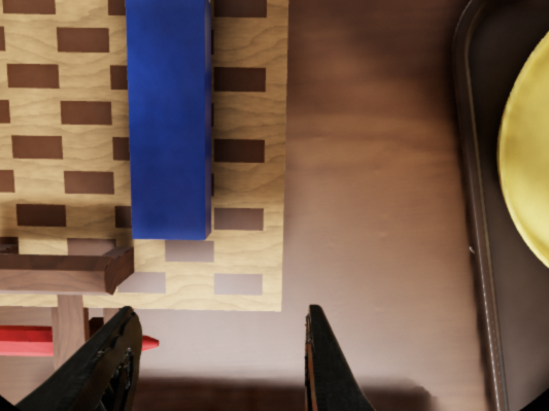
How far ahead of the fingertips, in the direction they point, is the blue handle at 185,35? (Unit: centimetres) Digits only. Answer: 8.7
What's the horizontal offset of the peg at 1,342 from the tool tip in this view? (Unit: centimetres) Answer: 12.3 to the left
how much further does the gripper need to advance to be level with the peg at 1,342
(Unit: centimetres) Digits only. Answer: 4.8
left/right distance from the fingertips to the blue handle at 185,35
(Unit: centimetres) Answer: 1.7 to the left
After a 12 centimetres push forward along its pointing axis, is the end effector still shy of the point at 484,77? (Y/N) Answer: Y
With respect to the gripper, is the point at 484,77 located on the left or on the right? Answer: right
